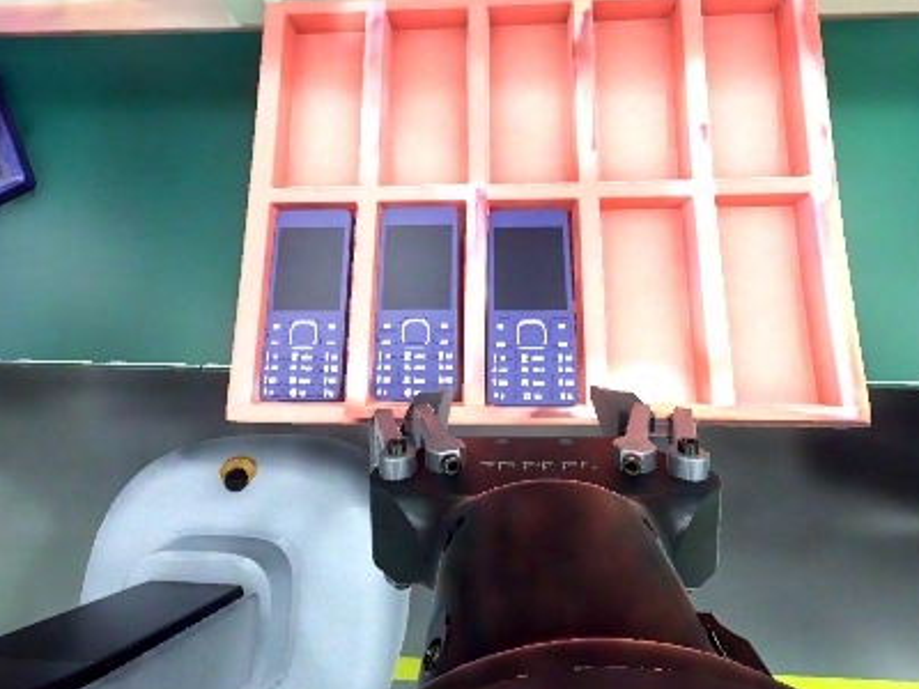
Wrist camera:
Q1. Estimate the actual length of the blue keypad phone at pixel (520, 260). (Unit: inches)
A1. 5.2 inches

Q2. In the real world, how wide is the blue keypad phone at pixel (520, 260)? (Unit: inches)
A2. 2.2 inches

